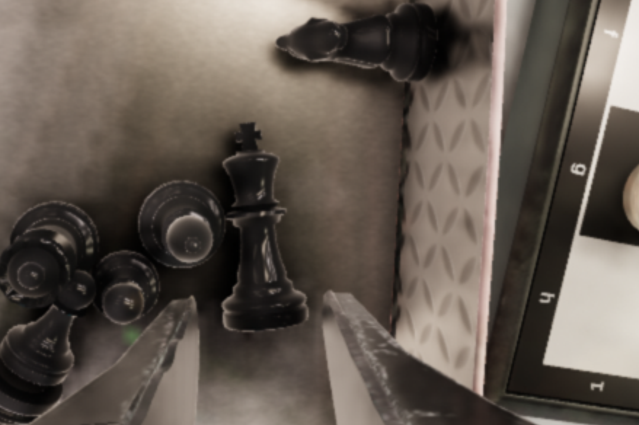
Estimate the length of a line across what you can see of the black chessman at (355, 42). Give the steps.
Real size ≈ 3.5 cm
Opposite edges: (275, 42), (436, 42)
Size in pixels = 436 - 275 = 161 px
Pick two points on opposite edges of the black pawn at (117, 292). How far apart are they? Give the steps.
Real size ≈ 1.6 cm
Opposite edges: (99, 311), (149, 261)
Size in pixels = √((149 - 99)² + (311 - 261)²) = 71 px
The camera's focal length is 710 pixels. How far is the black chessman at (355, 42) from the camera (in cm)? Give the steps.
Depth = focal length · real size / size in pixels = 710 · 3.5 / 161 = 15.4 cm
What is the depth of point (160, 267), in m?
0.17
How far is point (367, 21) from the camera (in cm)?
15.5
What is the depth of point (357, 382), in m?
0.10
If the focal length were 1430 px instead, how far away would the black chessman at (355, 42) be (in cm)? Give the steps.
Depth = focal length · real size / size in pixels = 1430 · 3.5 / 161 = 31.1 cm
